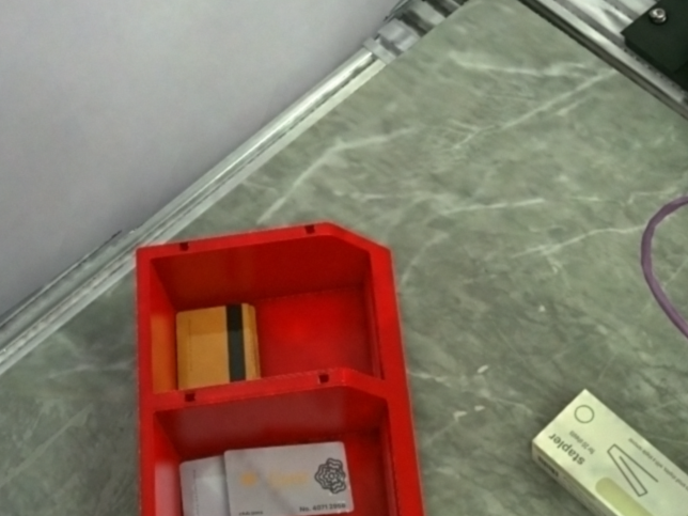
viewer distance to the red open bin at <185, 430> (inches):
37
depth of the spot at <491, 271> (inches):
41
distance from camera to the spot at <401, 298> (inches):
41
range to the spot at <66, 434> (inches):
40
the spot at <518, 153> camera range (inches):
43
